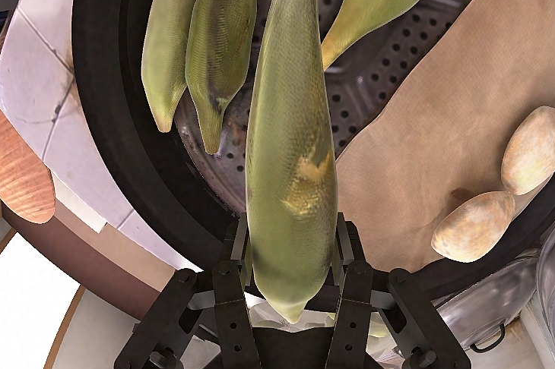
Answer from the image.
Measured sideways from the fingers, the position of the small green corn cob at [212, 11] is 5 cm left.
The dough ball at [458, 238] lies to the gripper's right.
